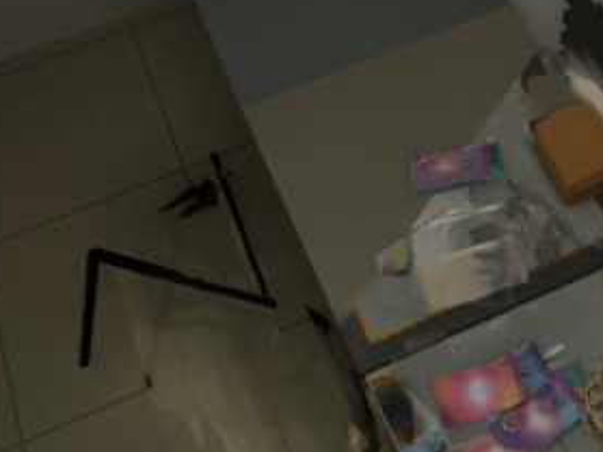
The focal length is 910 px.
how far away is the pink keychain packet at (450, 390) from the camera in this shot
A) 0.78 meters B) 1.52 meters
B

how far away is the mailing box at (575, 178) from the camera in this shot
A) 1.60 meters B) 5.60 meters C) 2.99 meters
A

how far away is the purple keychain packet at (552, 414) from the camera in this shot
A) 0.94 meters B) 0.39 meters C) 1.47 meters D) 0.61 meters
C

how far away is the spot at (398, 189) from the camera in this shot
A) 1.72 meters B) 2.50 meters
A

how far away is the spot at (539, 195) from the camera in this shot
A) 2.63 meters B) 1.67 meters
B

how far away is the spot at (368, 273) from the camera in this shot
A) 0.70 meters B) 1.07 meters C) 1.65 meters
C

